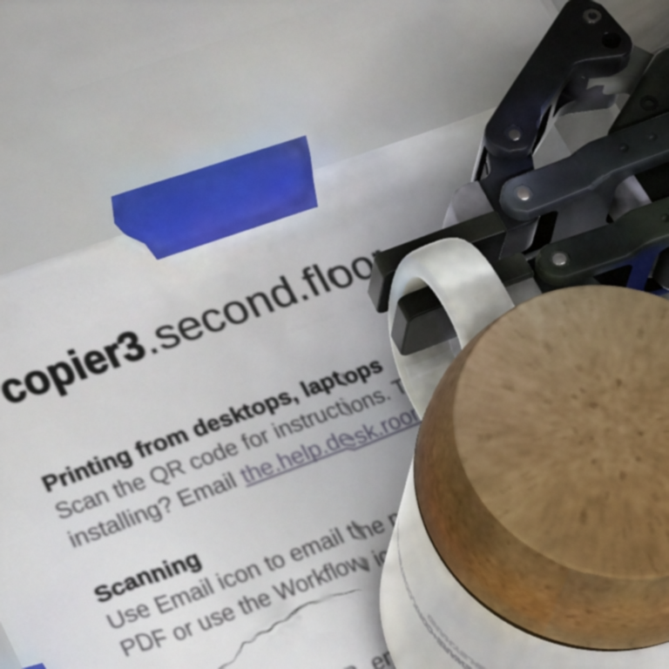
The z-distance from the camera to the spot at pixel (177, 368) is 28.6 inches.
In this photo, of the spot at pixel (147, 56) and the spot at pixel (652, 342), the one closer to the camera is the spot at pixel (652, 342).
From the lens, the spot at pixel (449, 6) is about 31.6 inches away.
